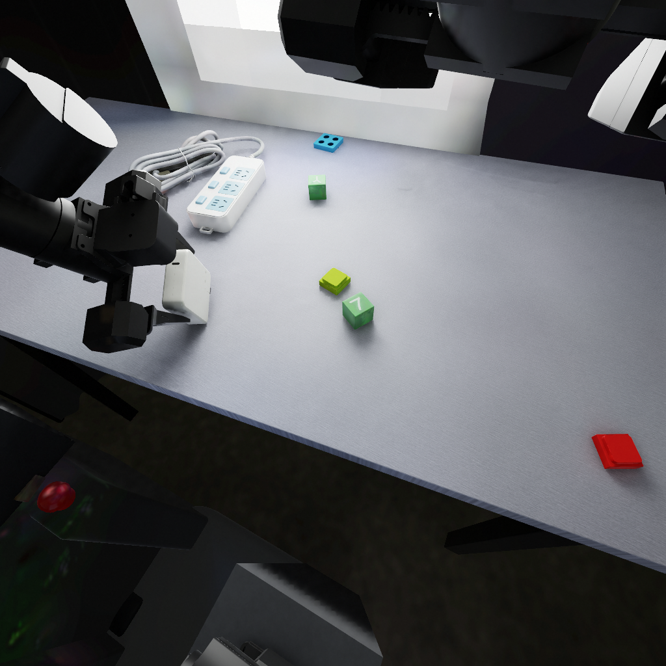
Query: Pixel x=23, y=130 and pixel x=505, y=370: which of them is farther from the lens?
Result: pixel x=505, y=370
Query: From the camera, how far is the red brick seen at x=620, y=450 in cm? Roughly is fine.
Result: 34
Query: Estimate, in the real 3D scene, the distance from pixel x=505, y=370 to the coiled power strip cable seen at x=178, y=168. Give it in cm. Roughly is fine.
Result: 64
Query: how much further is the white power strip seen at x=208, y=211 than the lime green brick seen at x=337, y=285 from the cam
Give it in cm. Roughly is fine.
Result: 7
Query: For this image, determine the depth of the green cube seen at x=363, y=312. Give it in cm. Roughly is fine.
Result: 42
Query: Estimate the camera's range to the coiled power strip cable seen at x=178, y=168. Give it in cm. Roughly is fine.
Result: 64
